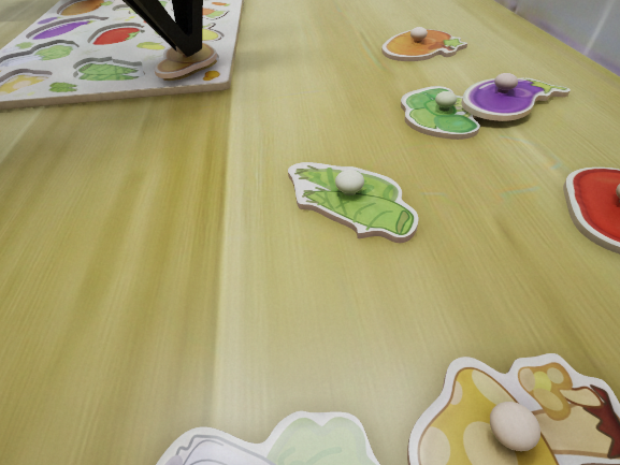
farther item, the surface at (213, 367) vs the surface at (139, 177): The surface at (139, 177).
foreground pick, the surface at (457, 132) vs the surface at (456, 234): The surface at (456, 234).
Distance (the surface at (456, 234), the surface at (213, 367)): 4.6in.
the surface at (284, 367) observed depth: 5.4in.
